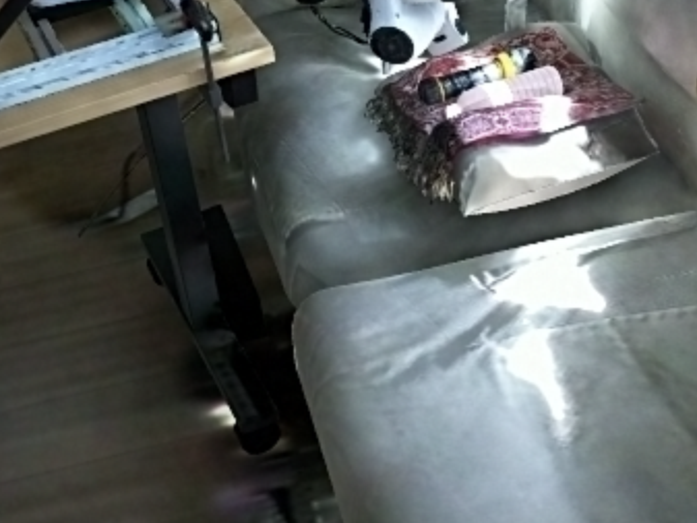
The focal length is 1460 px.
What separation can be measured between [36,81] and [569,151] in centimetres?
81.0

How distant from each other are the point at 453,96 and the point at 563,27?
1.051 ft

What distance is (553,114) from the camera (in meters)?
2.274

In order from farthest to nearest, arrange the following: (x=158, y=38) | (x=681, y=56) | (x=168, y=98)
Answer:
(x=168, y=98)
(x=681, y=56)
(x=158, y=38)

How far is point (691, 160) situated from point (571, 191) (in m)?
0.211

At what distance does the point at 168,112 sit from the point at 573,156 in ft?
2.251

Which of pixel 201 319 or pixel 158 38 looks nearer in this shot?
pixel 158 38

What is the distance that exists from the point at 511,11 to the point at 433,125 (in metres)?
0.340

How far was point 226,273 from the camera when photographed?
288.5 cm

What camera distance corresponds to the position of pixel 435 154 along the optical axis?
2268 millimetres

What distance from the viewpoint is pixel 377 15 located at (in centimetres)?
216.4

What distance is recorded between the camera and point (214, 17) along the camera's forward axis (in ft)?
7.087

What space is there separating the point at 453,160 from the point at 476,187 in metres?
0.054

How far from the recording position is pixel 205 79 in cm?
213.9

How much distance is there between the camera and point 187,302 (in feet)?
8.883

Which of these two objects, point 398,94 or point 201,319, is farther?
point 201,319

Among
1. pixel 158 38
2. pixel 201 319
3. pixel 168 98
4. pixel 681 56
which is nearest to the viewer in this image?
pixel 158 38

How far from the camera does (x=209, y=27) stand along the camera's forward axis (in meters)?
2.072

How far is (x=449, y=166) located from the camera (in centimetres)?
223.3

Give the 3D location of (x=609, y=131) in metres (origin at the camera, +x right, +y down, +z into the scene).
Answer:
(0.401, -0.201, 2.260)

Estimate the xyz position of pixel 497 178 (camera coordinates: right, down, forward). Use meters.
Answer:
(0.226, -0.126, 2.223)

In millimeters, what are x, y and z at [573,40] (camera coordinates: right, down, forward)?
(402, -394, 2609)
